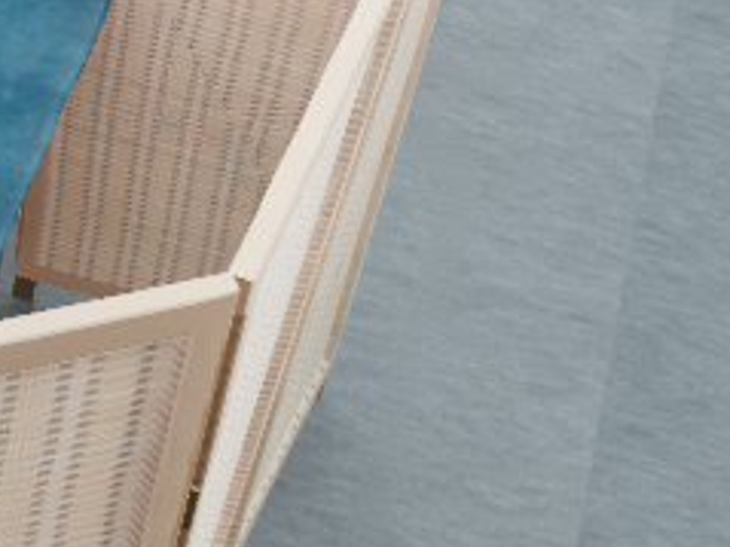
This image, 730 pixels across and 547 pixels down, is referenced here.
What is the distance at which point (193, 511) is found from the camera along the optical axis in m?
1.915

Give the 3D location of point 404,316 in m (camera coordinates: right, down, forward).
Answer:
(0.061, 0.066, 4.151)

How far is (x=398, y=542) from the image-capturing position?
12.617 feet

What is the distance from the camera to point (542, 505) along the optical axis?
12.966ft

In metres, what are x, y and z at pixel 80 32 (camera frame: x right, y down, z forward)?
(-0.358, -0.305, 3.387)

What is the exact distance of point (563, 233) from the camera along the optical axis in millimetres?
4350

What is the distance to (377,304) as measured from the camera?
163.60 inches

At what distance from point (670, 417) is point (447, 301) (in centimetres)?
38.4

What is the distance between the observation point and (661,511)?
3.995 meters

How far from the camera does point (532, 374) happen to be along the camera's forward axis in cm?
412.7

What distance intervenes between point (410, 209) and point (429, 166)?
0.109 meters

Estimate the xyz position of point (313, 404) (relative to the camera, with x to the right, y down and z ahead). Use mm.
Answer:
(-77, 195, 3987)

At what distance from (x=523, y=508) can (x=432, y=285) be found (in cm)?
43.9

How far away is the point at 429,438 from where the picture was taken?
3.992 meters

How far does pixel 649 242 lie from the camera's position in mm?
4379
